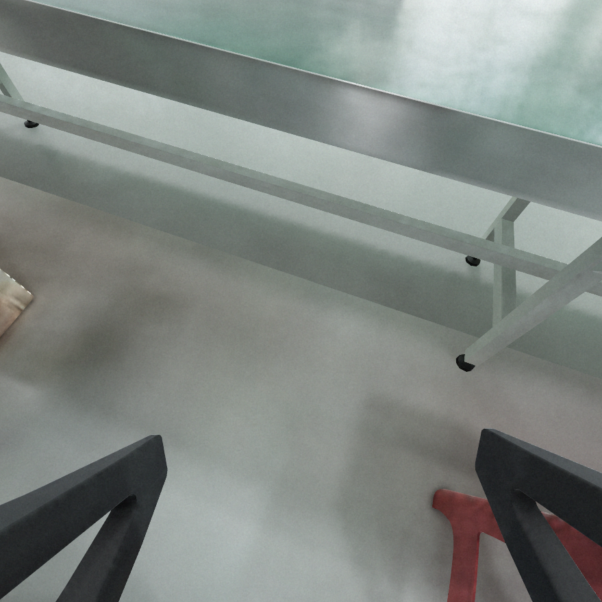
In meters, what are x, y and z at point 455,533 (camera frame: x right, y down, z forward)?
(0.306, 0.461, 0.561)

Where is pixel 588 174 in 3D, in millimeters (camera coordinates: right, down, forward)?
(109, -48, 111)

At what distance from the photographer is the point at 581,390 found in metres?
0.85

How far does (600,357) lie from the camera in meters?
0.91

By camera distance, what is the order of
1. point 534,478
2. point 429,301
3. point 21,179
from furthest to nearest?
1. point 21,179
2. point 429,301
3. point 534,478

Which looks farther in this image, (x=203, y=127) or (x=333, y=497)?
(x=203, y=127)

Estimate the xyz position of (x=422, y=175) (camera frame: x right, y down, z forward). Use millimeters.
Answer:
(584, -592, 1423)

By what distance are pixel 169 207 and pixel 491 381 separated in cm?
126.4

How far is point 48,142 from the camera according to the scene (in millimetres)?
1381

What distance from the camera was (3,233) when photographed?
1065 mm

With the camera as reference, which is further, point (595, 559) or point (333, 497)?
point (333, 497)

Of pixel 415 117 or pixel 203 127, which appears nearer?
pixel 415 117

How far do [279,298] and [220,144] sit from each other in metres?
0.93

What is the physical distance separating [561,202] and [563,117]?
3.2cm

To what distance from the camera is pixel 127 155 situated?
136.4 cm

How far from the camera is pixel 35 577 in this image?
57.4 cm

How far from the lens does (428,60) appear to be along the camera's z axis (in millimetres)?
139

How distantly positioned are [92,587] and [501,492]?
9.3cm

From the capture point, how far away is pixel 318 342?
0.89 m

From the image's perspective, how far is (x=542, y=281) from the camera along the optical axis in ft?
3.56

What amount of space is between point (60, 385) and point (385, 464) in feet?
2.77

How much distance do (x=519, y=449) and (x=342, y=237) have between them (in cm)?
112.9

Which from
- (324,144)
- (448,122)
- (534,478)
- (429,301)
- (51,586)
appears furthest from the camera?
(324,144)
